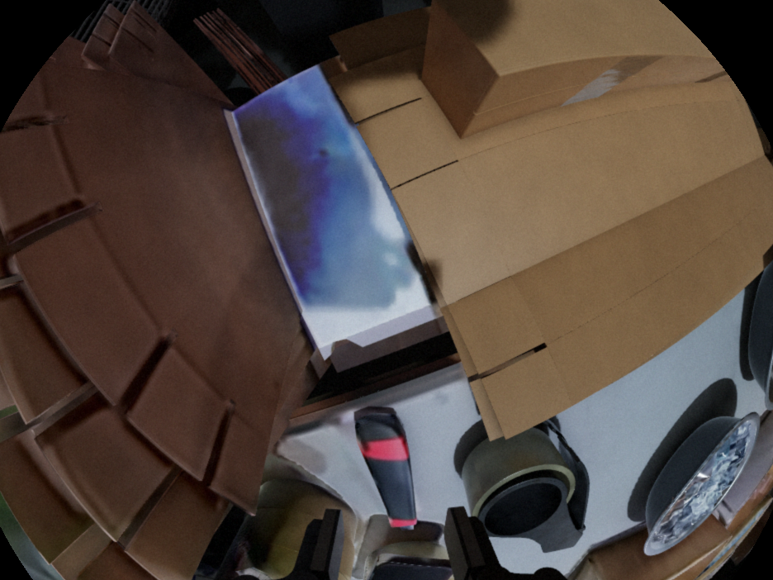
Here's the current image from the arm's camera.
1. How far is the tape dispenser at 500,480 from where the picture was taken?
18.1 centimeters
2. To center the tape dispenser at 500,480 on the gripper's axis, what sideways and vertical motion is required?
7.9 centimeters right, 3.0 centimeters down
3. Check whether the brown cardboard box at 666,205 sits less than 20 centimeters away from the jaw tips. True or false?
false
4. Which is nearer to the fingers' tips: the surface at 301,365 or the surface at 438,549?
the surface at 301,365
